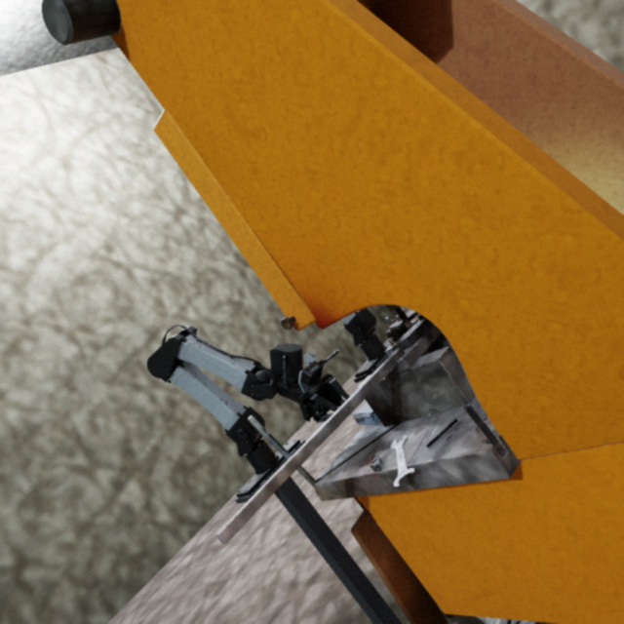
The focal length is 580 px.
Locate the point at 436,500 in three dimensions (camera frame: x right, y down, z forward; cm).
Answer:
(21.9, 33.2, 101.7)

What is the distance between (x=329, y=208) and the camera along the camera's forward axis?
32.53 inches

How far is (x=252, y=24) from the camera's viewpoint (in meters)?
0.751

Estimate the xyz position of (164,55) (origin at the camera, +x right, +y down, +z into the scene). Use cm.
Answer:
(-22.4, -39.0, 87.7)

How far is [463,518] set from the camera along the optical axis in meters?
0.995

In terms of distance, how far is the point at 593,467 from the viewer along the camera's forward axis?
0.773 m

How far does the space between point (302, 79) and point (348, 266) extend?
0.878 ft

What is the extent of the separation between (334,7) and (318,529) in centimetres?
117.0

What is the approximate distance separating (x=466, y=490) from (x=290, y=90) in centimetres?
68.1

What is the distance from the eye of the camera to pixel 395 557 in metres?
1.185

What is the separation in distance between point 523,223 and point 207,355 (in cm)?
88.7

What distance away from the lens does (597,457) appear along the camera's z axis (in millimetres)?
761

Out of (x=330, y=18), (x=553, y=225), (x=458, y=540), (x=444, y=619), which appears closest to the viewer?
(x=553, y=225)

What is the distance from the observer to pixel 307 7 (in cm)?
68.9

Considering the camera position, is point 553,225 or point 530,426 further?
point 530,426

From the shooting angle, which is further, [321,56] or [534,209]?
[321,56]

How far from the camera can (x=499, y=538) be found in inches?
37.92
